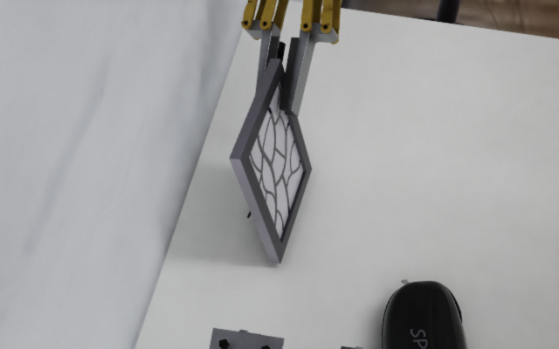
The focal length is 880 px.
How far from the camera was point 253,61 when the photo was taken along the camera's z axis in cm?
100.8

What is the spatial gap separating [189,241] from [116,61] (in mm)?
287

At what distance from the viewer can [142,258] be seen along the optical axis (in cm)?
76.1

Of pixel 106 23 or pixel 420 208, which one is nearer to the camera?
pixel 106 23

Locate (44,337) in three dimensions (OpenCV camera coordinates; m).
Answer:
(-0.148, 0.103, 0.555)

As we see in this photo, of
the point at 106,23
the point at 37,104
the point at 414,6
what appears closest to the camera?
the point at 37,104

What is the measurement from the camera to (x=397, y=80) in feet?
3.251

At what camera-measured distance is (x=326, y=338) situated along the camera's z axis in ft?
2.587

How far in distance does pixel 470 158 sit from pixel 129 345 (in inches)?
15.82

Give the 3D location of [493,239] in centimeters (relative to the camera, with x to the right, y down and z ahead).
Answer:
(21.0, 6.4, 85.7)

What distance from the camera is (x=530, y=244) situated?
85.3cm

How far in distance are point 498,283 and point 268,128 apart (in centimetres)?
26.5

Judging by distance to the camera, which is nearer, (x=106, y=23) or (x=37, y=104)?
(x=37, y=104)

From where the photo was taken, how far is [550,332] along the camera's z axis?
2.604 ft

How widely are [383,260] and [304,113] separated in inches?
8.00

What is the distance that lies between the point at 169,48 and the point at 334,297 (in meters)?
0.275

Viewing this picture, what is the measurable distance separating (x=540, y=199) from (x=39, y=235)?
0.549m

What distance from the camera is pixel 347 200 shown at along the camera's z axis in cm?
88.5

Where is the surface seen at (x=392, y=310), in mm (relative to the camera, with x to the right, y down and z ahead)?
(98, 118, 759)

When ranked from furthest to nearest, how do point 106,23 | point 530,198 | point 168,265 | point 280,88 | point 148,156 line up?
1. point 530,198
2. point 168,265
3. point 280,88
4. point 148,156
5. point 106,23

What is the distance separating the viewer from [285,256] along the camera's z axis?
2.763 ft

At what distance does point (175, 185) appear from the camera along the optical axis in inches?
32.90
